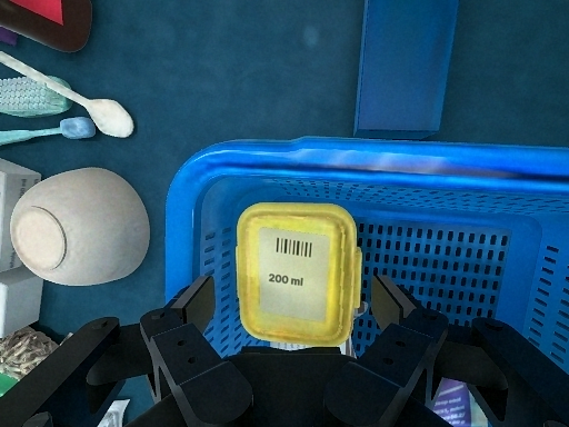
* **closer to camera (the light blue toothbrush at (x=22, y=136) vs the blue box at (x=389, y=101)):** The blue box.
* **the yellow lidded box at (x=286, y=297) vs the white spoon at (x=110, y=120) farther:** The white spoon.
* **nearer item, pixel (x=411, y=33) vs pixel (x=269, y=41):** Pixel (x=411, y=33).
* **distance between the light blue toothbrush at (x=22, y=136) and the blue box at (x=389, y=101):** 335 mm.
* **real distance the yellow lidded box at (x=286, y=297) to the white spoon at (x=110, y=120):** 232 mm.
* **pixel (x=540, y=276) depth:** 186 mm.
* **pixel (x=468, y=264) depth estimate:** 211 mm.
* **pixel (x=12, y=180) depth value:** 251 mm.
